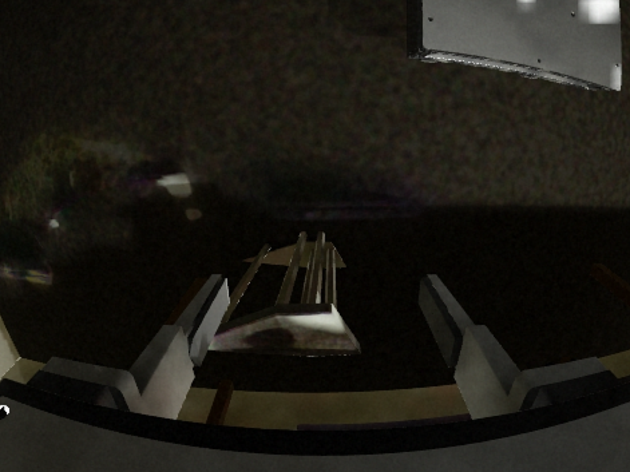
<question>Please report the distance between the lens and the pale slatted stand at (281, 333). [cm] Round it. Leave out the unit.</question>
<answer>55</answer>
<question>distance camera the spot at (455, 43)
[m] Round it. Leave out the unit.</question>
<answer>0.54</answer>
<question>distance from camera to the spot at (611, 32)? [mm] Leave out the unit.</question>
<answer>485</answer>
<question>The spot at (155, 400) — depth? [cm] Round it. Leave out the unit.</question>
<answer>8</answer>
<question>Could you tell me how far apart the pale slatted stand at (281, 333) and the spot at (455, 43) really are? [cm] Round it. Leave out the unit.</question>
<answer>60</answer>
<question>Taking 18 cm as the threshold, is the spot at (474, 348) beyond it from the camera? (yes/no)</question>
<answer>No.</answer>
